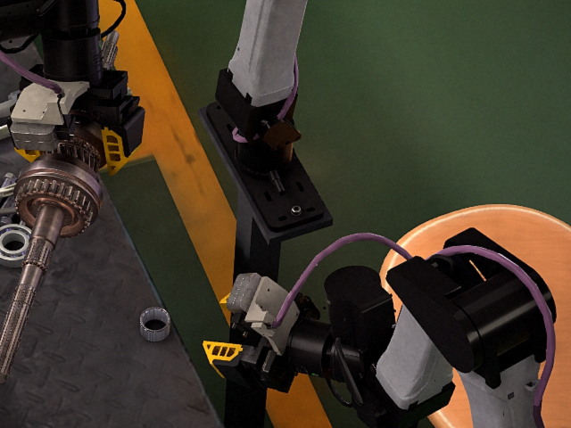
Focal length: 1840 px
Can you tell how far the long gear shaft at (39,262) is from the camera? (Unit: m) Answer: 1.70 metres
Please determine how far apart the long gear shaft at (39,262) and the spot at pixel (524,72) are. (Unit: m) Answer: 1.64 metres
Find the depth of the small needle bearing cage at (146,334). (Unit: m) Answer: 1.98 metres
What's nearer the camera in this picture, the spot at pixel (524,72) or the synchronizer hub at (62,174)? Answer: the synchronizer hub at (62,174)
